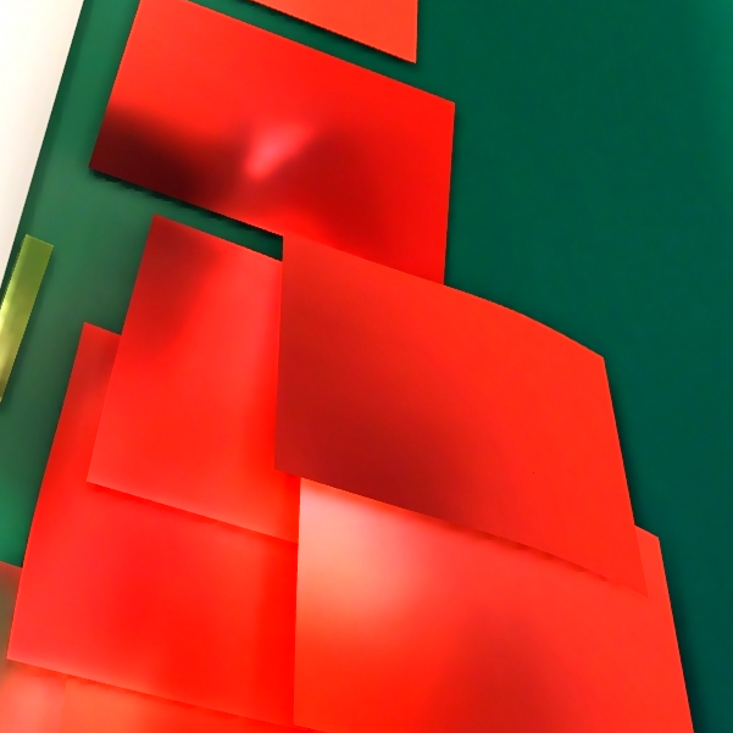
Input: quick q: the spot at pixel x=339, y=636 farther from cam than the spot at pixel x=264, y=26? Return a boolean.
Output: False
Input: How much distance separates the camera from the spot at pixel x=600, y=654? I need it in centimetres.
Output: ~69.2 cm.
Input: How much depth separates the spot at pixel x=377, y=621 from the spot at pixel x=379, y=189? I need it in centimetres.
Output: ~22.6 cm.
Input: How far does the spot at pixel x=599, y=31 lie from the point of view of this shot? I need it in centimetres.
Output: ~115.1 cm.
Input: What depth does the camera see the spot at pixel x=223, y=525 at? I need it in centimetres.
Output: ~65.6 cm.
Input: Let me check the distance from the spot at pixel x=264, y=26 to the spot at pixel x=223, y=525. I need it in centimetres.
Output: ~40.5 cm.
Input: What's the straight distance from the spot at pixel x=379, y=189 over to the spot at pixel x=600, y=654? I need it in centimetres.
Output: ~32.6 cm.
